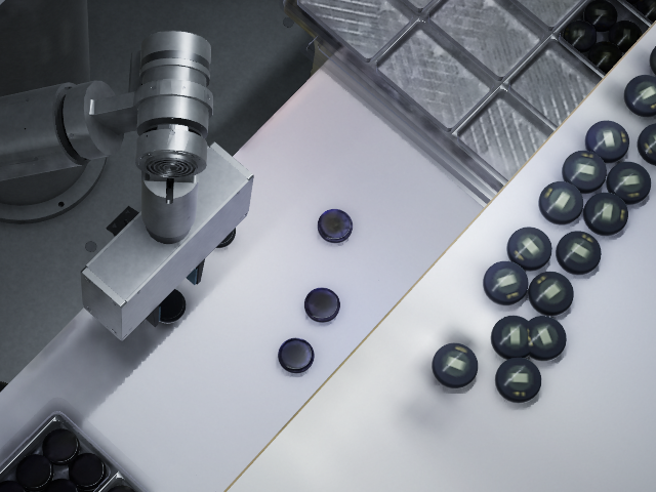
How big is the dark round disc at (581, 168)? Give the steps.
Physical size ≈ 3.1 cm
Opposite edges: (566, 158), (602, 183)
Size in pixels = sqrt((602 - 566)^2 + (183 - 158)^2) = 44 px
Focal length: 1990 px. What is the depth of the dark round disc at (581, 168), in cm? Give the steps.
Distance from the camera = focal length * physical size / size in pixels = 1990 * 3.1 / 44 = 140.2 cm
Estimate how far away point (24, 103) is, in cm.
146.5
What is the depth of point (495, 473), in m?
1.341
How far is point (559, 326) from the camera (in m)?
1.370
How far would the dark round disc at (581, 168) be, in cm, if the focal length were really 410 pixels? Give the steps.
Distance from the camera = focal length * physical size / size in pixels = 410 * 3.1 / 44 = 28.9 cm
